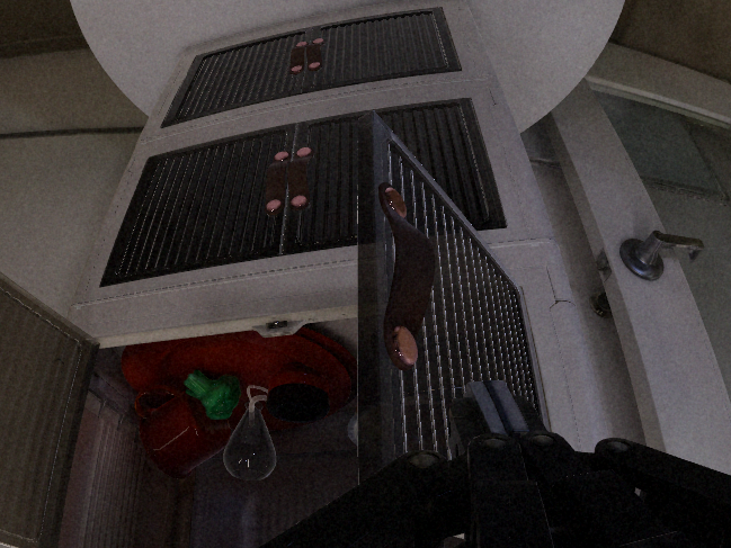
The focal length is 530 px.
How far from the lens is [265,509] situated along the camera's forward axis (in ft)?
1.94

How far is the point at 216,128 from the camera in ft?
2.02

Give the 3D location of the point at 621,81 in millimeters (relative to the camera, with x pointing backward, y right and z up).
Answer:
(-1308, 712, 563)

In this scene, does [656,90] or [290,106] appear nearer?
[290,106]

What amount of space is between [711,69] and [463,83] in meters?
1.56

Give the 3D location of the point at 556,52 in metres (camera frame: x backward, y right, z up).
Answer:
(-0.823, 0.327, 0.394)

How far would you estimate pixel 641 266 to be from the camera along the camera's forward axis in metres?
0.83

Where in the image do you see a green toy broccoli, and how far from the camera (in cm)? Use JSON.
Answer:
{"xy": [223, 395], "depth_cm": 52.3}

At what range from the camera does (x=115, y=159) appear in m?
1.06

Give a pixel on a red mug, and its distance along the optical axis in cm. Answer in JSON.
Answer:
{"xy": [186, 422], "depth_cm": 51.1}

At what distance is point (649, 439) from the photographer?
0.67m

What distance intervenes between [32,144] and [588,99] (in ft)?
4.46

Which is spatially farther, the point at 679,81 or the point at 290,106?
the point at 679,81

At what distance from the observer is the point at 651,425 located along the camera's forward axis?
0.68m

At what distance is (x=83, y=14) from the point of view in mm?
733

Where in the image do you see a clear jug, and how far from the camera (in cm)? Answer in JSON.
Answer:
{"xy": [255, 445], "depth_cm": 55.8}

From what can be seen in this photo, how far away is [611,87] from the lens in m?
1.32

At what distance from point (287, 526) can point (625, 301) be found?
0.62 m

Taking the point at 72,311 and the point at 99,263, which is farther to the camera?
the point at 99,263

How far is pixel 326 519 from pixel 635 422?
2.912 feet
